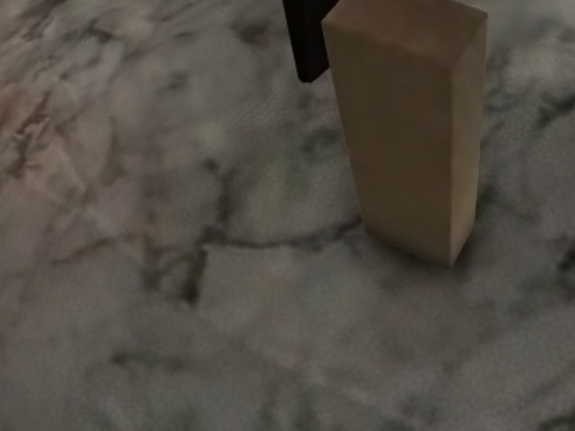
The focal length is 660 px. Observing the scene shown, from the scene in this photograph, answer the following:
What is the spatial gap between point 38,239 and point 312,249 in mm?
84

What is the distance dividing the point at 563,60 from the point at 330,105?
7.4cm

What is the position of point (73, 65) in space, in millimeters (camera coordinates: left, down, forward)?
(79, -52, 228)

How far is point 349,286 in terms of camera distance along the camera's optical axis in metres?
0.17

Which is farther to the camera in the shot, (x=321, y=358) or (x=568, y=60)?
(x=568, y=60)

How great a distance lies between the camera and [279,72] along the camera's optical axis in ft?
0.68

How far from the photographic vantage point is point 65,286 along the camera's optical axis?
0.18 metres

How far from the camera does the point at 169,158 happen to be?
0.647ft

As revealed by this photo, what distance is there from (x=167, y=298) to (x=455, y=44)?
107mm

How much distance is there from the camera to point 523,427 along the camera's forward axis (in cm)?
13.8

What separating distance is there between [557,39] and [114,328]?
0.521 feet

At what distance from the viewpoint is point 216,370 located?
0.16m

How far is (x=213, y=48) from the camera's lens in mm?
218

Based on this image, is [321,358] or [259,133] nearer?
[321,358]

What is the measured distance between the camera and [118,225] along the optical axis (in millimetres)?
189

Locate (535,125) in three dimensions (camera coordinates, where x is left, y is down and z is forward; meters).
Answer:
(-0.070, -0.025, 0.178)
